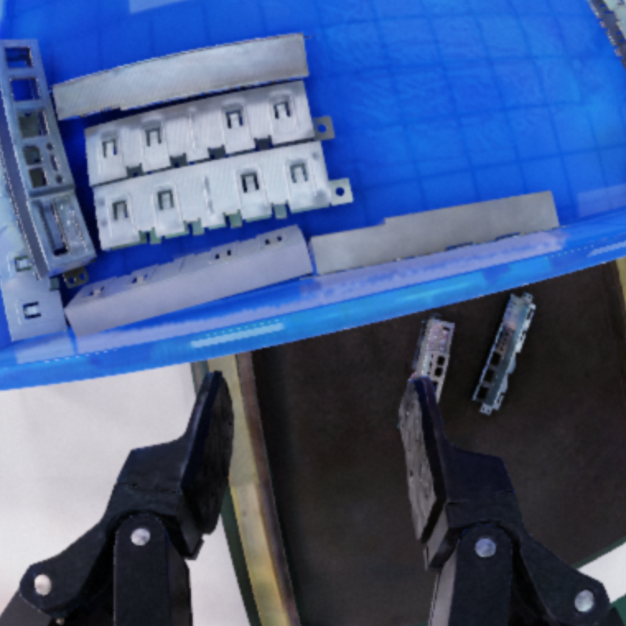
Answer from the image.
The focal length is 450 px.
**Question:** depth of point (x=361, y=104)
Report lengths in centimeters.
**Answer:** About 21 centimeters.

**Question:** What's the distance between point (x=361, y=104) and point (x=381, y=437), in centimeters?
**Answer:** About 37 centimeters.

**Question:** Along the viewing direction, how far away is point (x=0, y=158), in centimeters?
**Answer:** About 17 centimeters.

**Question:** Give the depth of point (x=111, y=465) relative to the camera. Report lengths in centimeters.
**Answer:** About 50 centimeters.

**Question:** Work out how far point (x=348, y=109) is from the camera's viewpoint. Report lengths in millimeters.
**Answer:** About 211 millimeters.

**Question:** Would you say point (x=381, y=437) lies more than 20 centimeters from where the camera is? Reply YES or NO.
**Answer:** YES.

